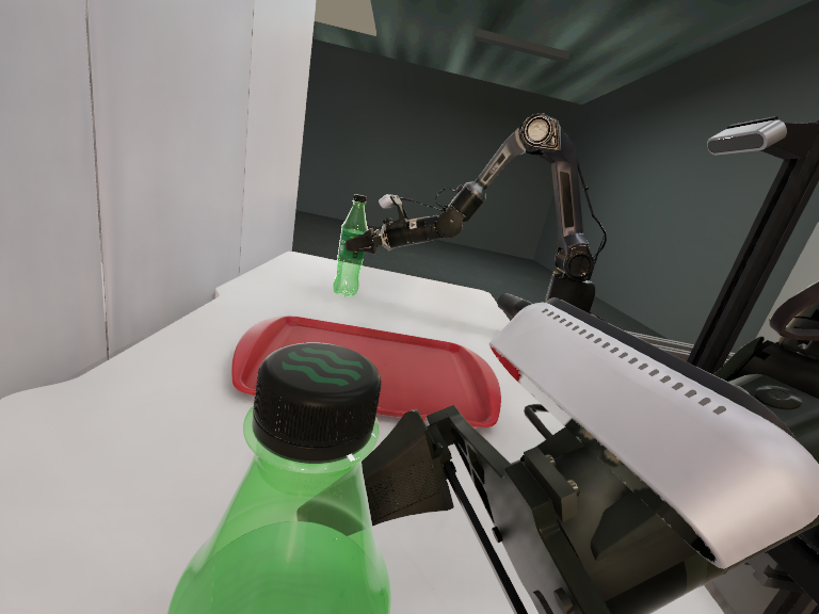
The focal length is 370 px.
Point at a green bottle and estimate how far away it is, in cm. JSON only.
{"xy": [357, 223], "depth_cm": 85.9}
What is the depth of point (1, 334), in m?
0.371
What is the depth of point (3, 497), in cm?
28.6
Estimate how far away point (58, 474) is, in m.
0.313
